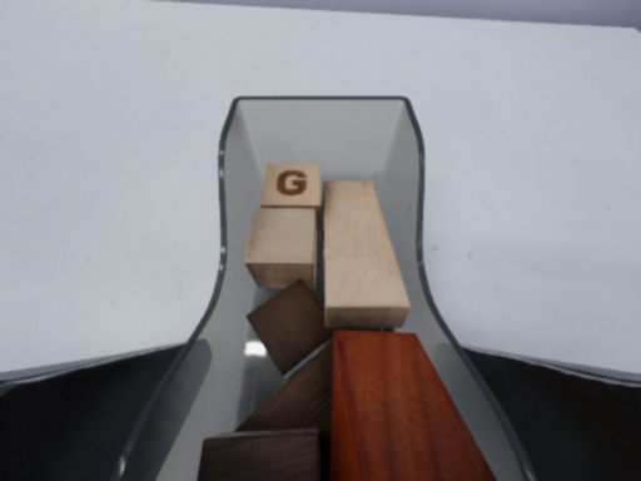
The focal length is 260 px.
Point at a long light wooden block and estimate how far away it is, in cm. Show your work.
Position in the image: (356, 264)
Opposite edges: (324, 255), (395, 254)
Size in the image = √((395 − 324)² + (255 − 254)²) = 71 px
Physical size ≈ 3.0 cm
Distance = focal length × physical size ÷ size in the image = 260 × 3.0 ÷ 71 = 11.0 cm
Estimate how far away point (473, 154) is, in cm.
19.6
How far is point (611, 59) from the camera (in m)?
0.277
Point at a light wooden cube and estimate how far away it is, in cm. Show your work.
Position in the image: (289, 256)
Opposite edges: (246, 248), (316, 248)
Size in the image = 316 − 246 = 70 px
Physical size ≈ 3.1 cm
Distance = focal length × physical size ÷ size in the image = 260 × 3.1 ÷ 70 = 11.5 cm
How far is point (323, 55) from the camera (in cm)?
28.1
